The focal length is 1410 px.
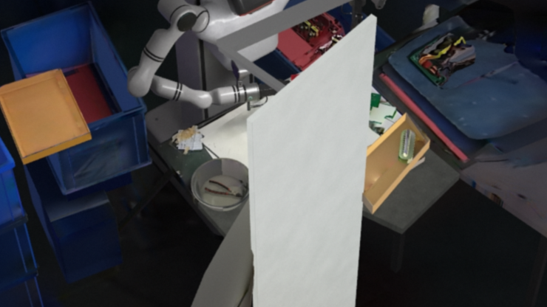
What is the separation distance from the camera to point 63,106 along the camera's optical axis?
4.682 m

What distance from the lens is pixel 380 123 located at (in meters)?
4.665

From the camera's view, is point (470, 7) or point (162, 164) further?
point (162, 164)

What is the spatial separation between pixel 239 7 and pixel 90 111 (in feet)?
3.279

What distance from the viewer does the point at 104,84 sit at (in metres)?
5.141

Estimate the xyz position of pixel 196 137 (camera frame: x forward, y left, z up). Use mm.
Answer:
(4632, 252, 52)

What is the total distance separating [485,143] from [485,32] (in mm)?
444

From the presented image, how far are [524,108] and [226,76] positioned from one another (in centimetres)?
102.2

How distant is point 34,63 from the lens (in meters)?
5.072

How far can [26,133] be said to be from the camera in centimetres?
461.5

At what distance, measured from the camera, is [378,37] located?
5.215 m

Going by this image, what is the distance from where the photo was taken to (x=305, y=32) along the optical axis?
5279mm

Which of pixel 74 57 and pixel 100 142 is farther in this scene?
pixel 74 57

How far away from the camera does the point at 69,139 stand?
459.8 cm

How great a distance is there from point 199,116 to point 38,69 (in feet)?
2.070

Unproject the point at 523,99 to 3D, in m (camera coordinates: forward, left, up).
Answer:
(4.759, -0.845, 0.183)

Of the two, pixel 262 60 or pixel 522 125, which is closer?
pixel 522 125
